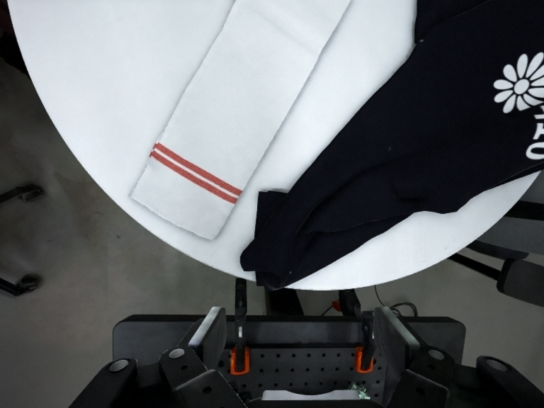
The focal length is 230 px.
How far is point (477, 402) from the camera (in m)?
0.082
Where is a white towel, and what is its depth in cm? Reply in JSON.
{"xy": [186, 171], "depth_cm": 34.9}
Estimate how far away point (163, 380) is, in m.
0.083
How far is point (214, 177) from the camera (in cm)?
35.5
